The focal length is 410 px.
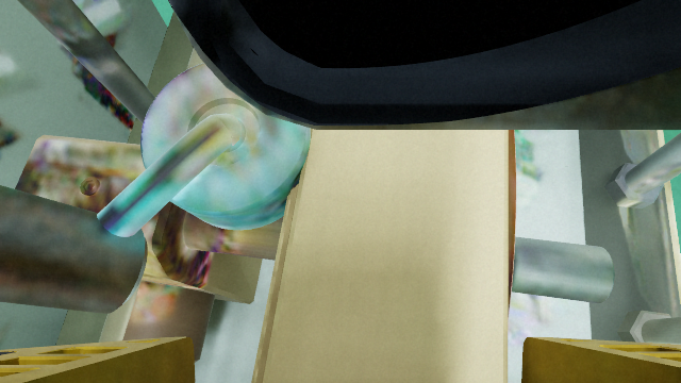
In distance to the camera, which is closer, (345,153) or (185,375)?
(185,375)

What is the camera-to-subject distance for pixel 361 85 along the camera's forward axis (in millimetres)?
18

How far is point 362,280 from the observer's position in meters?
0.101

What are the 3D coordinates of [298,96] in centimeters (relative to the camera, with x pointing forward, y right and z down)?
(1.9, -0.2, -0.4)

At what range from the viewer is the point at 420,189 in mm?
108

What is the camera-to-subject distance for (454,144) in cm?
11.2

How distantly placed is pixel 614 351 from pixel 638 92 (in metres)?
0.067

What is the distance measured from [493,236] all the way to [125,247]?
92 mm

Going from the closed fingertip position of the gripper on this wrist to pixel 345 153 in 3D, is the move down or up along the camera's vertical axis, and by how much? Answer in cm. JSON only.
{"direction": "up", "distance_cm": 4.9}

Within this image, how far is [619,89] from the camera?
1.5 centimetres

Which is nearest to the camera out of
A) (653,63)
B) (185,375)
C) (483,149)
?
(653,63)

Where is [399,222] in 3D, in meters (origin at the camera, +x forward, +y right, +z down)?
(0.105, 0.015, 0.008)

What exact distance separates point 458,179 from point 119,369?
3.35 inches

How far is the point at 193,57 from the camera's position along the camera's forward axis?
1.091 ft

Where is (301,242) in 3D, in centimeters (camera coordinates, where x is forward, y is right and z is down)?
(10.5, -1.0, 1.3)

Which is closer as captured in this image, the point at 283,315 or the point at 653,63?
the point at 653,63

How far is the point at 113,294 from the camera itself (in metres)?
0.100

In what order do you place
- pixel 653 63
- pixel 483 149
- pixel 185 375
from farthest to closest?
pixel 483 149, pixel 185 375, pixel 653 63

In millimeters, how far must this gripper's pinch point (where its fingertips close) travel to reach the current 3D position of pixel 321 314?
13

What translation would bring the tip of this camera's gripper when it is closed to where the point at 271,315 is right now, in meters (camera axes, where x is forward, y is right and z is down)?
(0.009, -0.022, -0.007)

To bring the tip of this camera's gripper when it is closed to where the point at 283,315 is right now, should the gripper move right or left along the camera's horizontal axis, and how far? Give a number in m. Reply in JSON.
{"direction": "left", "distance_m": 0.018}

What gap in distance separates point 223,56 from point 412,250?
0.290 feet

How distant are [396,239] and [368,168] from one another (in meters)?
0.021

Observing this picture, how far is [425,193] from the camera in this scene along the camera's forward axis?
107mm

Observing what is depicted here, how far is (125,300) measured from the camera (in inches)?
4.06

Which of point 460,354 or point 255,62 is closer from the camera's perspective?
point 255,62

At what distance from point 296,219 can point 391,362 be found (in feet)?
0.137
